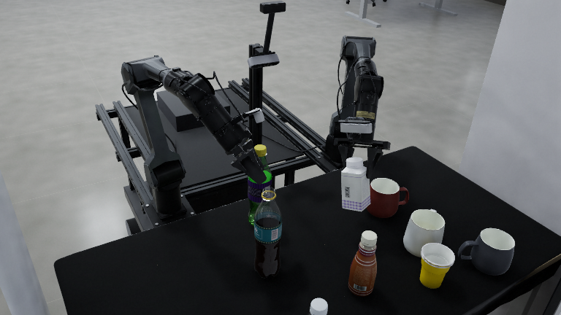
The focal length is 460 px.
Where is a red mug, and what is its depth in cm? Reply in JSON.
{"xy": [386, 188], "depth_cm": 133.3}
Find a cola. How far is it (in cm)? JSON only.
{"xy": [269, 240], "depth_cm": 102.3}
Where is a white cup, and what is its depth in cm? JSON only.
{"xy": [431, 232], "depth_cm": 112.6}
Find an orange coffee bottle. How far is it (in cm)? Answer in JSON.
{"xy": [364, 258], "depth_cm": 100.1}
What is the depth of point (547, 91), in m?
1.21
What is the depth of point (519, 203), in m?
1.36
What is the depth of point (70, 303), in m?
1.01
